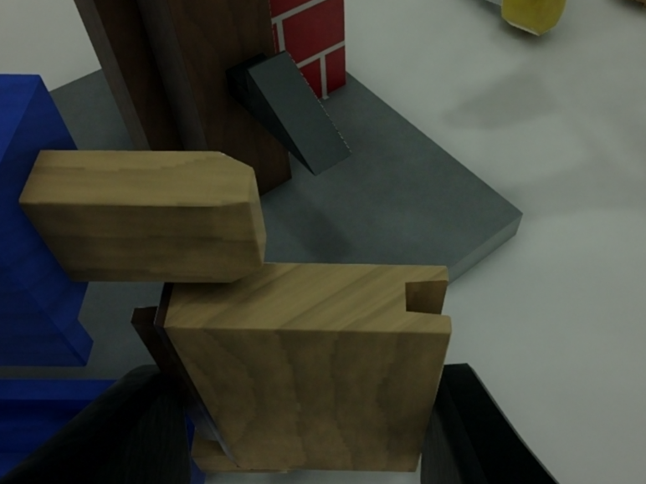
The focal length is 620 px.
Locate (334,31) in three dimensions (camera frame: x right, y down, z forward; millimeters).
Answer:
(3, -55, 160)

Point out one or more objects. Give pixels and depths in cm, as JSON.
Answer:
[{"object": "knob", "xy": [538, 2], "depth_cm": 18.9}, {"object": "board", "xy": [357, 337], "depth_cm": 6.1}]

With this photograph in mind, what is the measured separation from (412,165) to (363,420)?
9.1 cm

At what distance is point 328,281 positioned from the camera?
6.4 centimetres

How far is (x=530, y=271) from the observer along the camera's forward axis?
0.150 meters

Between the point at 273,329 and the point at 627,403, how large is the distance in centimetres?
10.2

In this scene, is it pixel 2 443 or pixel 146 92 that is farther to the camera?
pixel 146 92

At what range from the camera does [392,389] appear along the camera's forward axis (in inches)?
2.81

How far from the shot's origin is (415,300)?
66 millimetres

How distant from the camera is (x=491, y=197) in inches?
5.94

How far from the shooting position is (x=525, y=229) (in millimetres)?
158

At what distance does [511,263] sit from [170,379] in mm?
99

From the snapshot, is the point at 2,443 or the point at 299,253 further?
the point at 299,253

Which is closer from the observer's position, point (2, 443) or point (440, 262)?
point (2, 443)

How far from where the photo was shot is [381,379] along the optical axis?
69mm

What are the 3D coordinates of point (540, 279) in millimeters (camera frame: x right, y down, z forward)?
(53, 9, 149)

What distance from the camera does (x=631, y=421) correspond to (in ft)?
0.419
